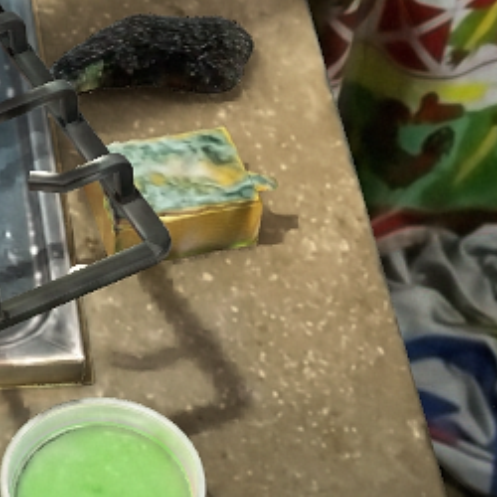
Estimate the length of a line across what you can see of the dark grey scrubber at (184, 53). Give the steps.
Actual span ≈ 13.2 cm
Edge pixels: (66, 53), (252, 53)
Span in pixels = 252 − 66 = 186 px
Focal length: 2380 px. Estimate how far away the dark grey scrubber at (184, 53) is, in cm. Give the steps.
Distance = focal length × actual span ÷ span in pixels = 2380 × 13.2 ÷ 186 = 168.9 cm
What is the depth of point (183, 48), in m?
1.655
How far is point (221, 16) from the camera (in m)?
1.698
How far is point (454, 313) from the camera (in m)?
2.574
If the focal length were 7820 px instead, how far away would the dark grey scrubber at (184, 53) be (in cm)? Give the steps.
Distance = focal length × actual span ÷ span in pixels = 7820 × 13.2 ÷ 186 = 555.0 cm
